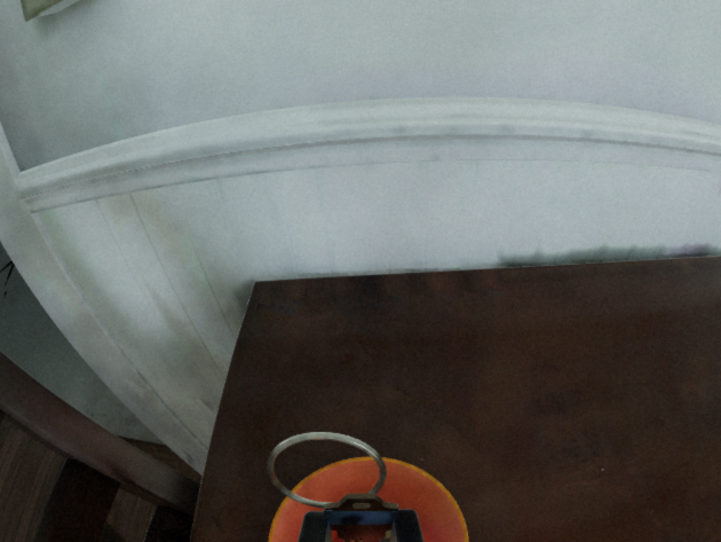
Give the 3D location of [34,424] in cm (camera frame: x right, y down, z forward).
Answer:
(-17.7, 8.4, 14.1)

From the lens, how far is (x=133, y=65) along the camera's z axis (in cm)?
24.1

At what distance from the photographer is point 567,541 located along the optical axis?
6.37 inches

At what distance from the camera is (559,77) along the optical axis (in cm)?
24.3

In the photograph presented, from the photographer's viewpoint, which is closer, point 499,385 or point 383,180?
point 499,385

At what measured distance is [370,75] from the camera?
0.255 meters

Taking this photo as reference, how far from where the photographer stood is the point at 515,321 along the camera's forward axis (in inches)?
11.75

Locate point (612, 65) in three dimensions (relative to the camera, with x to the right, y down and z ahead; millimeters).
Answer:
(205, -166, 229)

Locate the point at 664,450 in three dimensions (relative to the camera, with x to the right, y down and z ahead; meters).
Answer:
(0.216, 0.129, 0.187)

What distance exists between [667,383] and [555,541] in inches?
6.38

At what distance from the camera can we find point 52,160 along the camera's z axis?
293 mm

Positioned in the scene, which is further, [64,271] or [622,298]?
[64,271]

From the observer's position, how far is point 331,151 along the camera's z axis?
0.280m

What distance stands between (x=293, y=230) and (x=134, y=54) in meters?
0.213

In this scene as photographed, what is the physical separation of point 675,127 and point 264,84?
35.8 cm

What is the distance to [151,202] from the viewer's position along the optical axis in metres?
0.321

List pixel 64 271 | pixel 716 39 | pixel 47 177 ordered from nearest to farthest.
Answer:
pixel 716 39 < pixel 47 177 < pixel 64 271

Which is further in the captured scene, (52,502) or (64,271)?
(64,271)

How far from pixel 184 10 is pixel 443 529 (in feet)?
1.194

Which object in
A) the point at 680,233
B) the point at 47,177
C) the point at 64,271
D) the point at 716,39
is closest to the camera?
the point at 716,39

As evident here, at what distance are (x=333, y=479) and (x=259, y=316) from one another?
201 millimetres

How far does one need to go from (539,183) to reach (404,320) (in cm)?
16.7

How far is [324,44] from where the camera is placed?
240 millimetres
